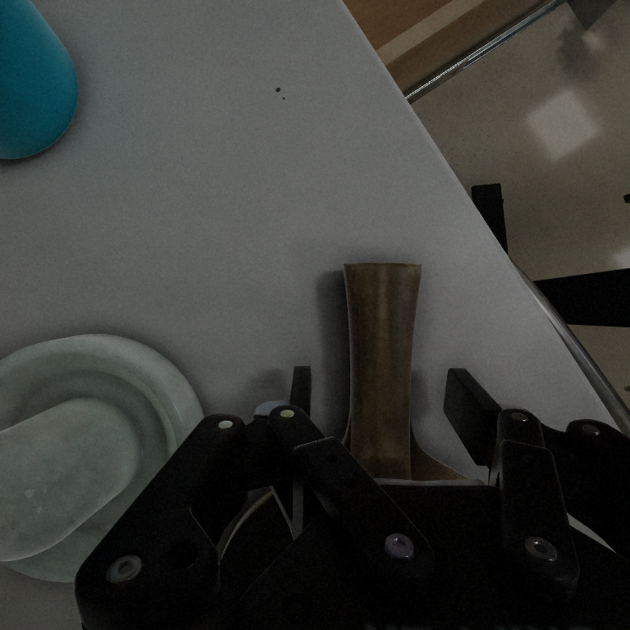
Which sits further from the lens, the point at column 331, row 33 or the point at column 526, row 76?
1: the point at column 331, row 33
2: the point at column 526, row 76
2: the point at column 526, row 76

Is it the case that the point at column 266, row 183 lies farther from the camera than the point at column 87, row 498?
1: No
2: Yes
2: Yes

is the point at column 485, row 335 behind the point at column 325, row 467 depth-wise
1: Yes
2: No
1: Yes

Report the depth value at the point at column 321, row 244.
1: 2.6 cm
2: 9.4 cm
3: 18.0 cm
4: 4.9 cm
3: 18.0 cm

